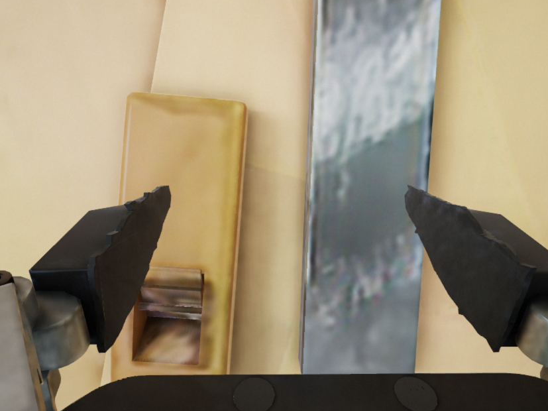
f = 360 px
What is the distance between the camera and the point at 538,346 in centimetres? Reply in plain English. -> From the viewpoint of this photo, the point at 538,346 is 6.8 cm away.
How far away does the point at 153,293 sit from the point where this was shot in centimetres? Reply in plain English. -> The point at 153,293 appears at a camera distance of 17.3 cm.
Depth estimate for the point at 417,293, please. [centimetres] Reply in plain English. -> The camera is separated from the point at 417,293 by 18.0 cm.
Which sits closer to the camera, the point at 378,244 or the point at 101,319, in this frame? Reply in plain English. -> Of the point at 378,244 and the point at 101,319, nearest the camera position is the point at 101,319.
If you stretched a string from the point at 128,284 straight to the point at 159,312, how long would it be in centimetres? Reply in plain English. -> The point at 128,284 and the point at 159,312 sit about 10.6 cm from each other.
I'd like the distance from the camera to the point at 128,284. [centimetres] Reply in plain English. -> The distance from the camera to the point at 128,284 is 8.6 cm.
